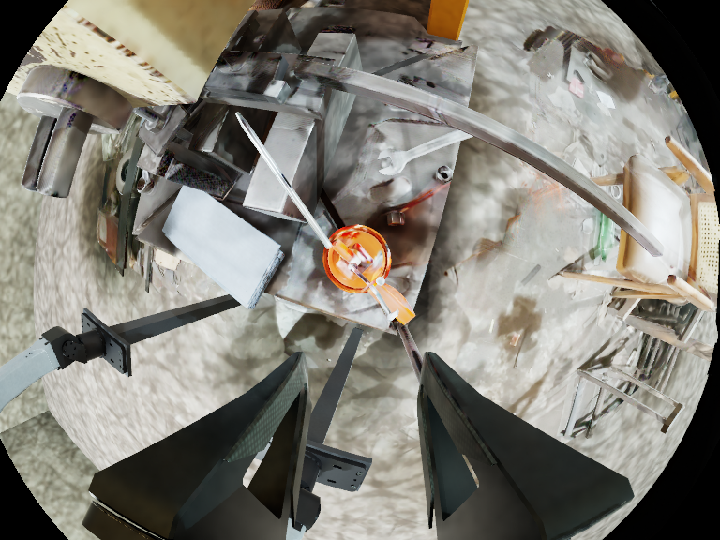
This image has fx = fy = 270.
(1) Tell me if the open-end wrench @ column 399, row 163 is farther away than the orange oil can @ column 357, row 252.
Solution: yep
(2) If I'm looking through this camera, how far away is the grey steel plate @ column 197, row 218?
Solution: about 34.8cm
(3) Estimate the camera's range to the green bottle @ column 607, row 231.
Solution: about 95.0cm
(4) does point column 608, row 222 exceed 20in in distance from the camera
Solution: yep
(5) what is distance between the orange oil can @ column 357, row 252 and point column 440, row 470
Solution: about 20.5cm
